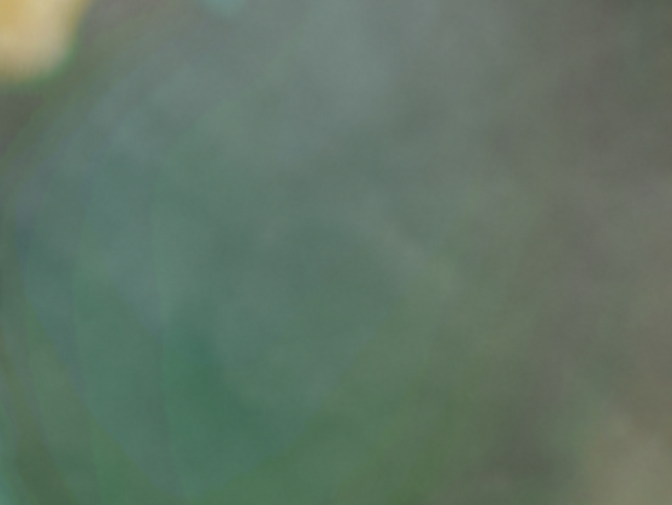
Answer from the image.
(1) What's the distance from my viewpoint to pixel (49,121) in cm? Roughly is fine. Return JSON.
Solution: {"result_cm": 13}
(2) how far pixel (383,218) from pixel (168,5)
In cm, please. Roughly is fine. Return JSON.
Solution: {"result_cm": 3}
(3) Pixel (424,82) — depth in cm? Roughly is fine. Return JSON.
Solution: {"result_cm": 14}
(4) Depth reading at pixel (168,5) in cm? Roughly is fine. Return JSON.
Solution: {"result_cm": 13}
